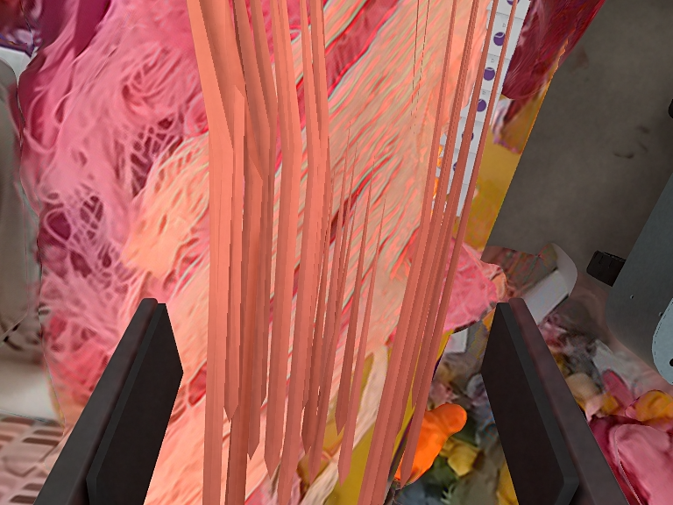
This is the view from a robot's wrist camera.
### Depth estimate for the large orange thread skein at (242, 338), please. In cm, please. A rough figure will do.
I'd say 15cm.

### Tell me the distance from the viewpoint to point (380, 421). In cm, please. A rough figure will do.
Around 17cm.

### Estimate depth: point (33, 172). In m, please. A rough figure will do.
It's about 0.40m away.

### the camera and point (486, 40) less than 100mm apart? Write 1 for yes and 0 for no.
0

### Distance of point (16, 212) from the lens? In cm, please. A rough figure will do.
Looks like 41cm.

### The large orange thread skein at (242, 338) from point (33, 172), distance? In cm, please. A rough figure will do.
Best guess: 33cm.

